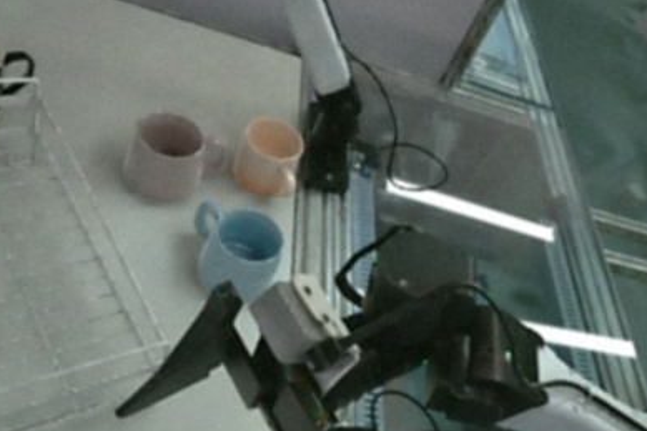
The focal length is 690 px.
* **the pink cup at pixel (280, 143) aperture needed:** 8.7 cm
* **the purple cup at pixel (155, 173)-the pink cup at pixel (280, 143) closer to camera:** the purple cup
